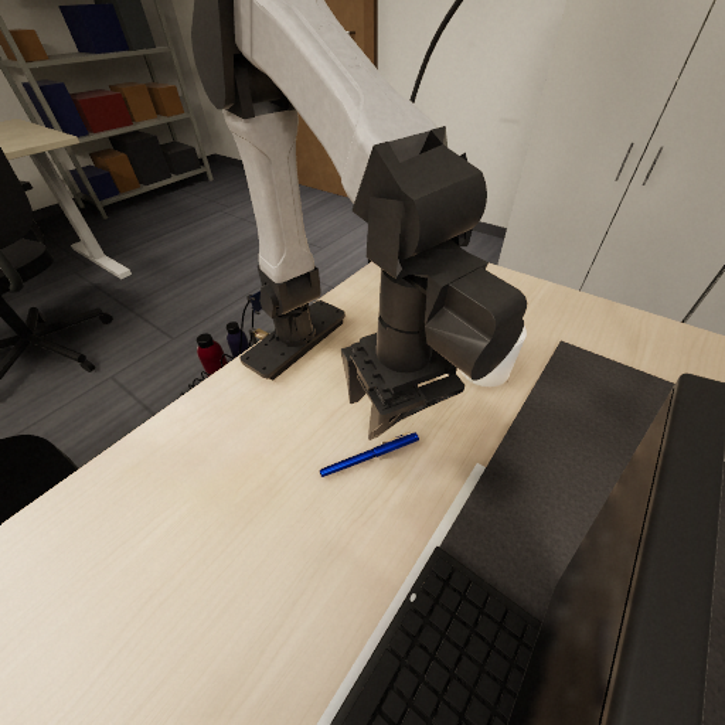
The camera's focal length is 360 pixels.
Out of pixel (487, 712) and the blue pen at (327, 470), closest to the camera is pixel (487, 712).
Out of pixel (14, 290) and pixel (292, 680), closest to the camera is pixel (292, 680).
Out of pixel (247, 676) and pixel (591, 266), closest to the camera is pixel (247, 676).
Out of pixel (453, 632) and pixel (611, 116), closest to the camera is pixel (453, 632).
